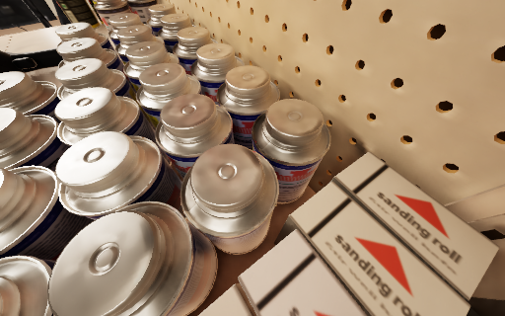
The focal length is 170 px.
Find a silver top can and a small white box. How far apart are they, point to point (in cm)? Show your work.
Silver top can: pixel (243, 211), depth ≈ 10.0 cm
Small white box: pixel (331, 222), depth ≈ 9.4 cm
Gap across the image ≈ 5.0 cm
Depth gap = 10.0 − 9.4 = 0.6 cm
Straight-line distance = √(gap across the image² + depth gap²) = √(5.0² + 0.6²) = 5.0 cm
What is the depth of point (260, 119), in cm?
15.8
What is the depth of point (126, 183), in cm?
11.2
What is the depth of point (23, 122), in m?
0.134
